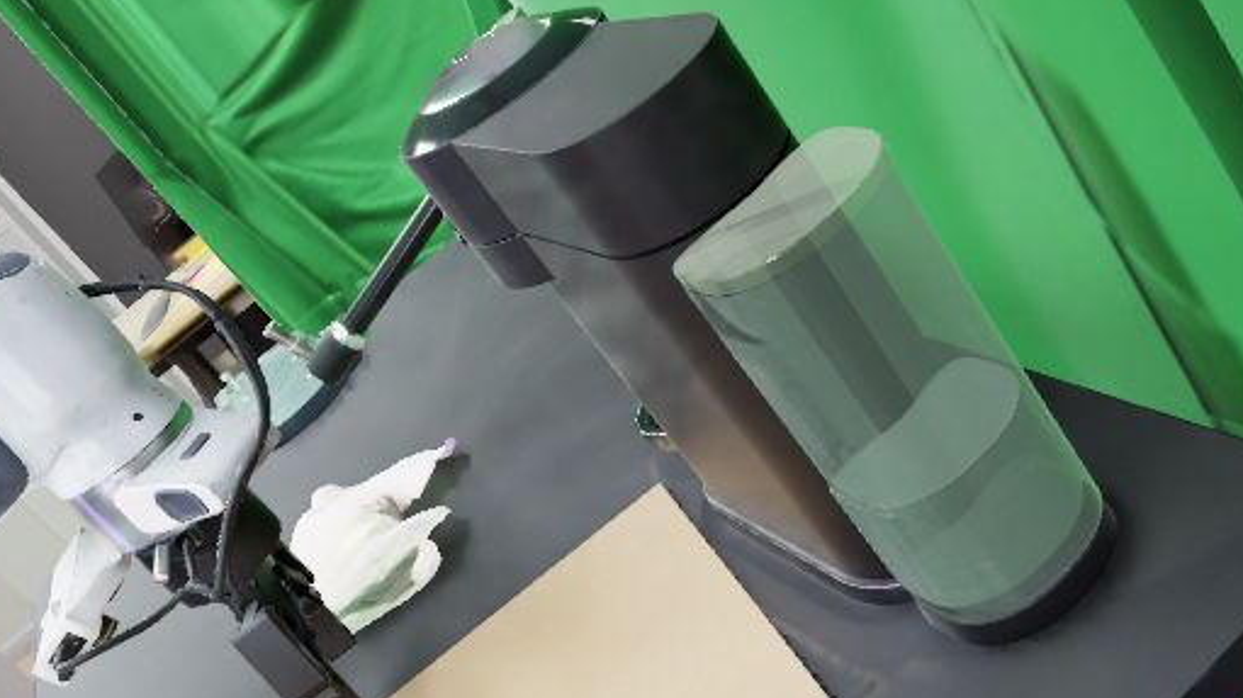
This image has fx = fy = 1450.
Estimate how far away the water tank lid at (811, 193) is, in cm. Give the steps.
True size ≈ 9.9 cm
Endpoints: (703, 293), (878, 133)
Size in the image = √((878 − 703)² + (293 − 133)²) = 237 px
Depth = focal length × true size ÷ size in the image = 1450 × 9.9 ÷ 237 = 60.6 cm
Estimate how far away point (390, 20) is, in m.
1.859
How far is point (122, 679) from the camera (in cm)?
125.8
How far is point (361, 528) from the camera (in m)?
1.131
